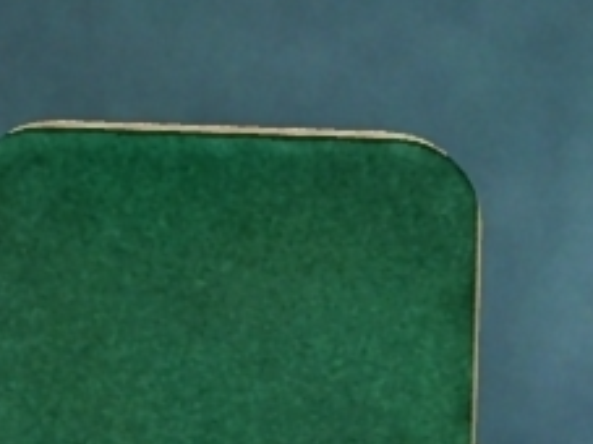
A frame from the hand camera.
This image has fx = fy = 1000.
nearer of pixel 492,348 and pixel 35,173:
Pixel 35,173
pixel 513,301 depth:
188 millimetres
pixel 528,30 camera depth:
180 millimetres
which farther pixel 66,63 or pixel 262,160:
Pixel 66,63
